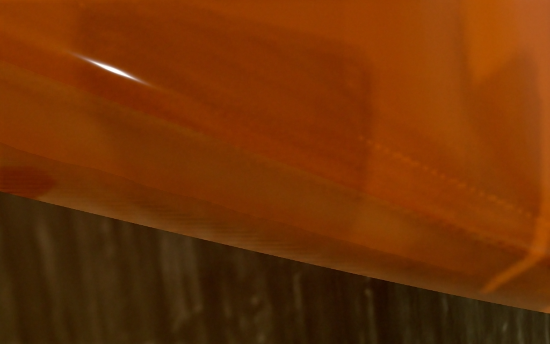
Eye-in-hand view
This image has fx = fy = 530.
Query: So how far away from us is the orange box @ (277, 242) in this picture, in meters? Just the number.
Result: 0.074
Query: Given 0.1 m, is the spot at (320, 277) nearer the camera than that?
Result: no
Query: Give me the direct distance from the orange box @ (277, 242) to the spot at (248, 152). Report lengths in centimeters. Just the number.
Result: 2.5
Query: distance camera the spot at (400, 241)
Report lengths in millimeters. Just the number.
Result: 78
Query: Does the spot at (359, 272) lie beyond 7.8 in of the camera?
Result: no
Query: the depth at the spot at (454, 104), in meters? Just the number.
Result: 0.069
